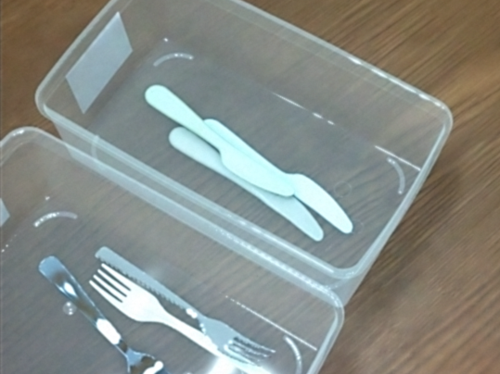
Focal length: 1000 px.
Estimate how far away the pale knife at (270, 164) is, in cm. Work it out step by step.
True size ≈ 16.4 cm
Endpoints: (209, 119), (351, 224)
Size in the image = √((351 − 209)² + (224 − 119)²) = 177 px
Distance = focal length × true size / size in the image = 1000 × 16.4 / 177 = 92.7 cm
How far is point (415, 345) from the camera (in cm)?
83.4
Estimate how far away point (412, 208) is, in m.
0.90
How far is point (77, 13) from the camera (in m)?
0.99
